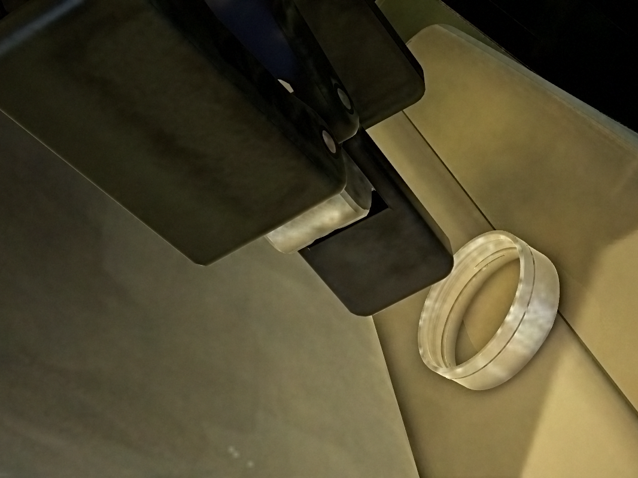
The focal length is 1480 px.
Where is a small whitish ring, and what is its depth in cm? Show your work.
Pixel: (489, 270)
Endpoints: (444, 376), (532, 248)
Apparent size = √((532 − 444)² + (376 − 248)²) = 155 px
True size ≈ 3.2 cm
Distance from the camera = focal length × true size / apparent size = 1480 × 3.2 / 155 = 30.6 cm
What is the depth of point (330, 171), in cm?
21.8
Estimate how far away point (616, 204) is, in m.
0.31
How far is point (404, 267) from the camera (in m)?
0.27
